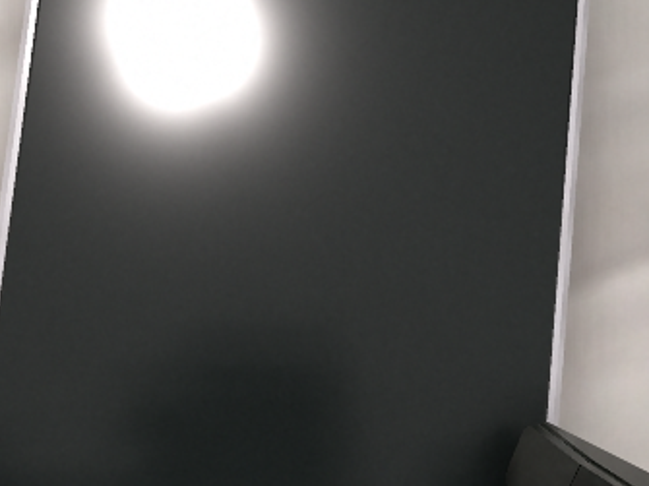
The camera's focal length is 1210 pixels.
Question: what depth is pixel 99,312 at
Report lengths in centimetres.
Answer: The distance from the camera to pixel 99,312 is 15.3 cm.

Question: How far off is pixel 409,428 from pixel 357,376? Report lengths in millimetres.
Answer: Straight-line distance, pixel 357,376 to pixel 409,428: 9 mm.

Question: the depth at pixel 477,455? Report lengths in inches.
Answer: Seen from the camera, pixel 477,455 lies at a depth of 6.1 in.

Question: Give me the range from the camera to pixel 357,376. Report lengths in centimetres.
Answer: The z-distance from the camera to pixel 357,376 is 15.4 cm.

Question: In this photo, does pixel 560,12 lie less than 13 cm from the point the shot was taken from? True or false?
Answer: false

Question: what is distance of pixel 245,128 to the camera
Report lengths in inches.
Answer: In this image, the depth of pixel 245,128 is roughly 6.2 in.

